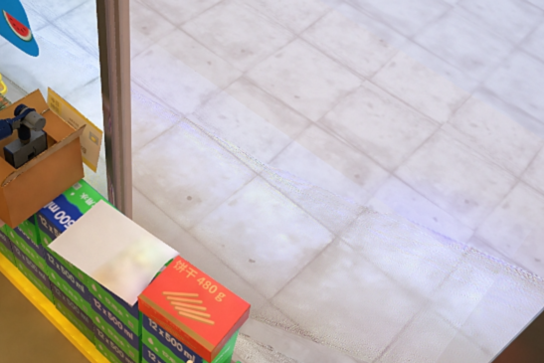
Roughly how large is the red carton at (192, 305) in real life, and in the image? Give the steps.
Physical size ≈ 33.2 cm
Opposite edges: (156, 278), (232, 336)
Apparent size = sqrt((232 - 156)^2 + (336 - 278)^2) = 96 px
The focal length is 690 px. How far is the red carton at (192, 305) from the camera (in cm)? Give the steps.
Distance from the camera = focal length * physical size / apparent size = 690 * 33.2 / 96 = 238.6 cm
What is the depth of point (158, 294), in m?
2.35
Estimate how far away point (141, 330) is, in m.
2.62
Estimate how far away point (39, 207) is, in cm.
256.8
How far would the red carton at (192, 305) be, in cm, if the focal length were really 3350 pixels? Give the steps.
Distance from the camera = focal length * physical size / apparent size = 3350 * 33.2 / 96 = 1158.5 cm
